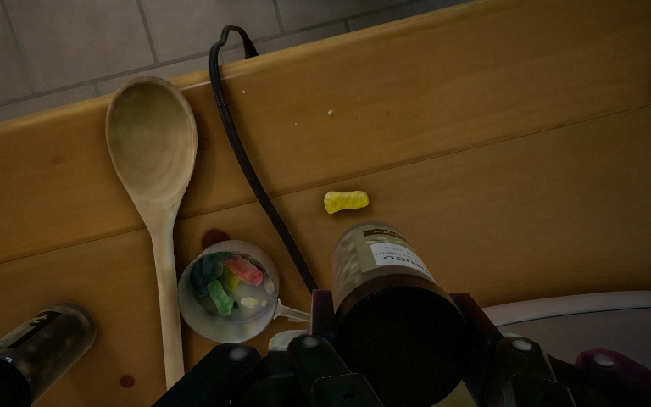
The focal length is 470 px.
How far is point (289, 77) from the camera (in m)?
0.29
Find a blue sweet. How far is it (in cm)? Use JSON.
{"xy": [201, 287], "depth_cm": 30.7}
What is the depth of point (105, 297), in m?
0.32
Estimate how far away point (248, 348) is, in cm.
11.9
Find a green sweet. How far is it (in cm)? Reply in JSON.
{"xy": [213, 288], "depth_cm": 30.7}
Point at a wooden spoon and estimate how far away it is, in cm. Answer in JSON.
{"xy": [140, 130], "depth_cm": 28.8}
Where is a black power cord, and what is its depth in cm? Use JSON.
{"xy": [214, 81], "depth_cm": 28.3}
